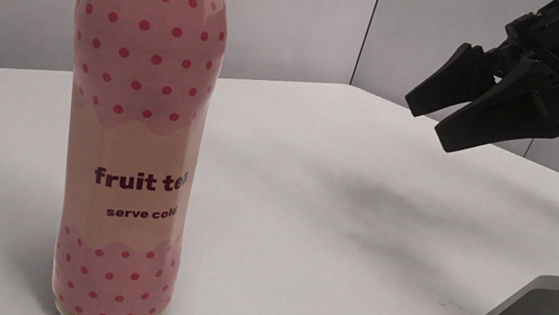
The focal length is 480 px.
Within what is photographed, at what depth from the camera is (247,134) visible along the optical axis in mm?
599

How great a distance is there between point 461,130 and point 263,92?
50.7cm

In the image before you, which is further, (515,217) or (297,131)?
(297,131)

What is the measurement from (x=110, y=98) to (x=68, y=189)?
0.058 metres

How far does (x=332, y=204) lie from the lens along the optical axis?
1.532 ft

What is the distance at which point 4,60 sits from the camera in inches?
26.17

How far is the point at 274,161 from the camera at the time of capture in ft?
1.756

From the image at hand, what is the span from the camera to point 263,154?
1.794 ft

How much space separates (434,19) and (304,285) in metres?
0.790

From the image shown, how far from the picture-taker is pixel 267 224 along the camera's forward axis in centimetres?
39.6

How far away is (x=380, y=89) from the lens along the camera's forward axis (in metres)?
1.063

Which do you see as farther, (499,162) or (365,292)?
(499,162)

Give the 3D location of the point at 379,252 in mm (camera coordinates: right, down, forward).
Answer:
(83, 79, 402)

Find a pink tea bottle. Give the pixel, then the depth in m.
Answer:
(152, 47), 0.183 m

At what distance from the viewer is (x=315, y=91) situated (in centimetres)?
94.3

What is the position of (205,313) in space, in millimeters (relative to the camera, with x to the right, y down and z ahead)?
(-43, 92, 276)

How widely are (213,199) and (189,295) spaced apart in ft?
0.439

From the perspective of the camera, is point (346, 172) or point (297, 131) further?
point (297, 131)
